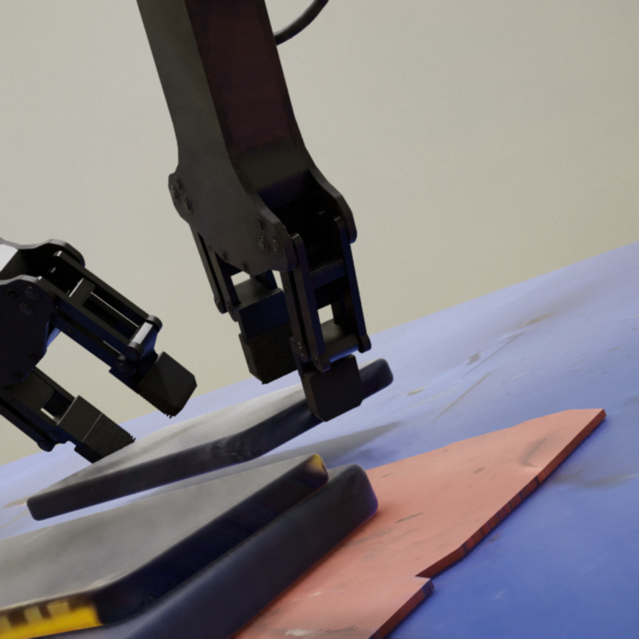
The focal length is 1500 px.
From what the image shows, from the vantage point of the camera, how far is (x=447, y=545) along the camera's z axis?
32.1 centimetres

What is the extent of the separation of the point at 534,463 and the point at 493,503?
0.027m

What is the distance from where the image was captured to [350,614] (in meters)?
0.300

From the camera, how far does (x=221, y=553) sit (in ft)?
1.099

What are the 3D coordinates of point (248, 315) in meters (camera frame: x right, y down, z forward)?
(-0.025, -0.001, 0.521)

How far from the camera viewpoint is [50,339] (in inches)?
22.50

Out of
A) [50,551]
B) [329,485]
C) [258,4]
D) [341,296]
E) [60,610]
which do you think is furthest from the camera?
[341,296]

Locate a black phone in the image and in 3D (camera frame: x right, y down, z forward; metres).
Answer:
(45,564), at (-0.069, 0.062, 0.377)

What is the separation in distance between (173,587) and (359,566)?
4.3 cm

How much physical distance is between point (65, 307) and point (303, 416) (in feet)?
0.357

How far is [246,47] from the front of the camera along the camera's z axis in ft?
1.481

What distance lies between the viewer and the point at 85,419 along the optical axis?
0.614 meters

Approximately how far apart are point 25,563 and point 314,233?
0.146 metres

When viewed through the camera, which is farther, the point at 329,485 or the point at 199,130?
the point at 199,130

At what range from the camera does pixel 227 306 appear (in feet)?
1.722

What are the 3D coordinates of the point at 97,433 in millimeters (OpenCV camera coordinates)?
(-91, 47, 613)

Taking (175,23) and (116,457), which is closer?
(175,23)

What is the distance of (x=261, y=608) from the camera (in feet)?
1.084
